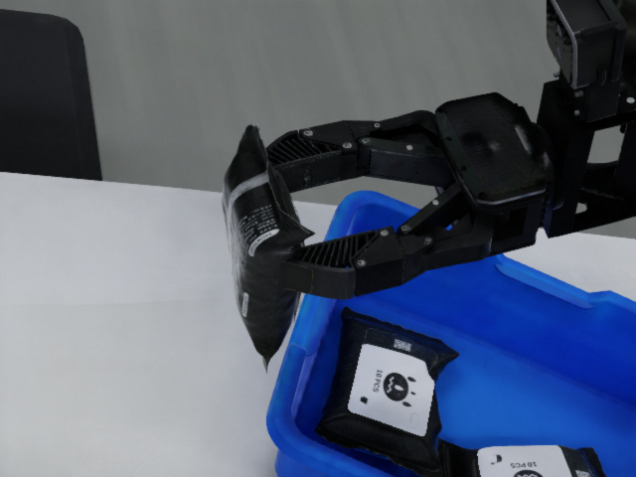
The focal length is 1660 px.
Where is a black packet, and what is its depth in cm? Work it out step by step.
Pixel: (249, 187)
Edge pixels: (255, 125), (284, 337)
Apparent size = √((284 − 255)² + (337 − 125)²) = 214 px
Actual size ≈ 12.9 cm
Depth = focal length × actual size / apparent size = 1660 × 12.9 / 214 = 100.1 cm
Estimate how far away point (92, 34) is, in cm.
241.5
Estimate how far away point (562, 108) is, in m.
0.94
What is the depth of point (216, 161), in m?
2.33
